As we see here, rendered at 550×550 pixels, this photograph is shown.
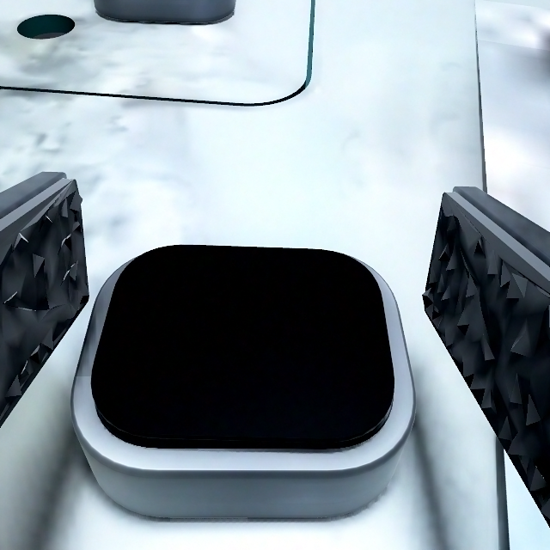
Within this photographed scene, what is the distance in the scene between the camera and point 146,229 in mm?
149

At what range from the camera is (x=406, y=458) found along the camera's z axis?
0.357 feet

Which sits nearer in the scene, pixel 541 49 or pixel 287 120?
pixel 287 120

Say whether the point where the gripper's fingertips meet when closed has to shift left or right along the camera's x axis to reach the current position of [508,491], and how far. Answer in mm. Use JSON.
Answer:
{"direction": "right", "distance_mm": 46}

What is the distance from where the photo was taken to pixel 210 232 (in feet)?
0.491

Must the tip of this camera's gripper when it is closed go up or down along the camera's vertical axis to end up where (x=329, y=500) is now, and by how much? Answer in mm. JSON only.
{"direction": "down", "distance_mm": 44}

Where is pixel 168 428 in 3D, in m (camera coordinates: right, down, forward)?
(-0.017, 0.024, 0.084)

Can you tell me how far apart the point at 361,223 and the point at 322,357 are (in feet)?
0.227

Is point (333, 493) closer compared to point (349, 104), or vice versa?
point (333, 493)

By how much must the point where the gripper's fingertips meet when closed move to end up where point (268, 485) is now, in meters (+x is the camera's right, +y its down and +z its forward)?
(0.002, 0.039, -0.006)

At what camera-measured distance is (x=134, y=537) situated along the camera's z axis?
0.319ft

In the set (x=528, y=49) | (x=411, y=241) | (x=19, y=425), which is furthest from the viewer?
(x=528, y=49)

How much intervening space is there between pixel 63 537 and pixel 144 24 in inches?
8.15

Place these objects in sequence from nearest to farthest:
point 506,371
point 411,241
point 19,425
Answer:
1. point 506,371
2. point 19,425
3. point 411,241

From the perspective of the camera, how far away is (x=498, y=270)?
0.067 meters

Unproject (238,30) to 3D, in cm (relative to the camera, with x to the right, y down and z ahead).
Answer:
(-1.6, -10.6, 23.2)

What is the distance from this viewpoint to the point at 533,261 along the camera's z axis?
2.39 inches

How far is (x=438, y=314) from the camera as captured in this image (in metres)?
0.089

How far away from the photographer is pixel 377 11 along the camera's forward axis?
0.249 m

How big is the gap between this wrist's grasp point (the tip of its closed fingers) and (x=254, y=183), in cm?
7.5

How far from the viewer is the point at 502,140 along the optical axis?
0.585 ft

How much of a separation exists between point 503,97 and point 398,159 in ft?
0.185

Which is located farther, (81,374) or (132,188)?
(132,188)

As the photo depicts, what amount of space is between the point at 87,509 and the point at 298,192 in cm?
10.2

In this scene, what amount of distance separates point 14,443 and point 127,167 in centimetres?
9.0

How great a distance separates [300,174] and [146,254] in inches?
2.90

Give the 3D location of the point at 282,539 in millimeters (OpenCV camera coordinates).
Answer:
(1, 48, 98)
